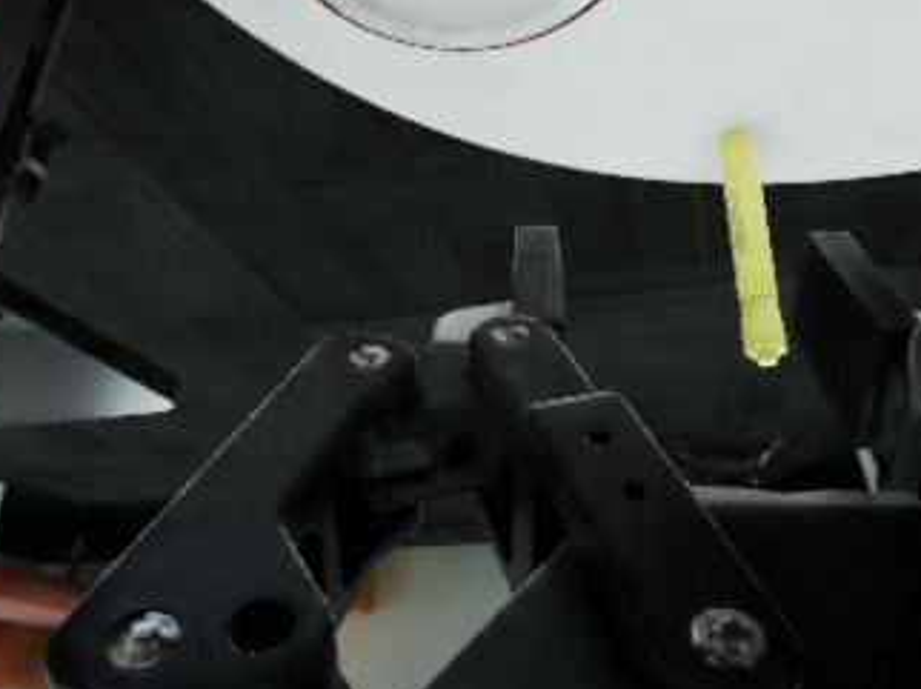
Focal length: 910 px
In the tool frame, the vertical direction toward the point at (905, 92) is down.
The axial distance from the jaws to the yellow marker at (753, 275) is 21.6 cm.
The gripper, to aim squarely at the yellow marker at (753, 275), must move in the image down.
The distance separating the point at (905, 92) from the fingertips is 31.0 cm.
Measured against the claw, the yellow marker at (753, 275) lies right.
